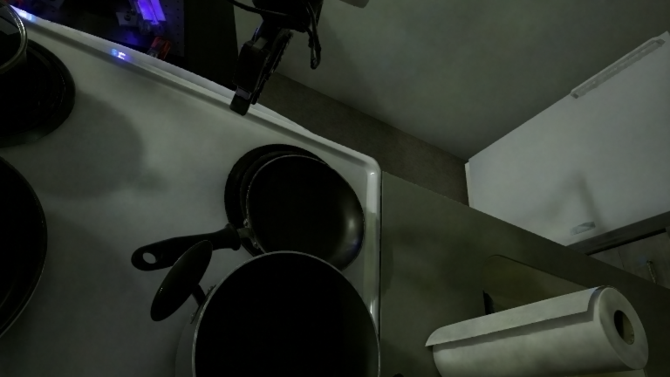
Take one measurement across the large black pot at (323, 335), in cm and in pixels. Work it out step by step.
True size: about 26.0 cm
Edges: (151, 308), (369, 308)
Apparent size = 369 - 151 = 218 px
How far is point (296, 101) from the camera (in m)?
2.075
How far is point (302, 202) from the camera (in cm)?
66.7
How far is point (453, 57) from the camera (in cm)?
193.6
